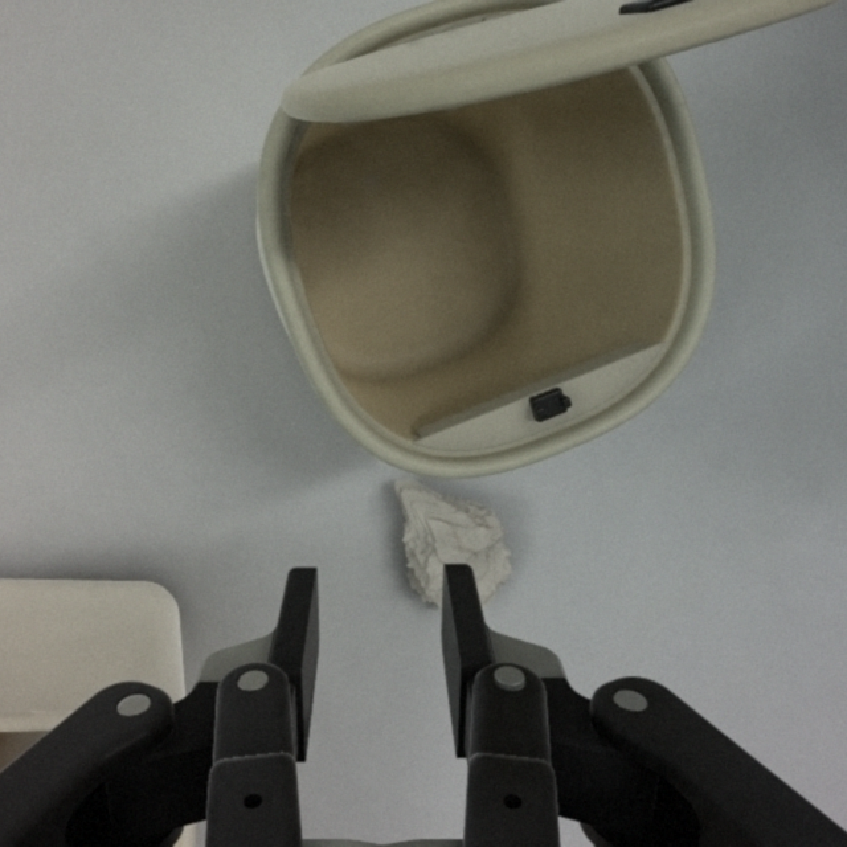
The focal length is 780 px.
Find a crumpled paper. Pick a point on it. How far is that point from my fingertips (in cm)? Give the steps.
Where the fingertips would meet: pixel (380, 603), depth ≈ 17.6 cm
Crumpled paper: pixel (450, 539), depth ≈ 35.3 cm
Forward = object depth − fingertip depth = 35.3 − 17.6 = 17.7 cm
Right of the fingertips ≈ 3.3 cm
Down from the fingertips ≈ 1.2 cm
Straight-line distance = √(forward² + right² + down²) = √(17.7² + 3.3² + 1.2²) = 18.0 cm
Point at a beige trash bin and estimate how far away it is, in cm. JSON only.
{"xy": [457, 163], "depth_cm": 35.1}
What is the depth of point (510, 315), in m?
0.362
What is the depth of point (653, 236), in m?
0.256
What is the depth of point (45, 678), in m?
0.252
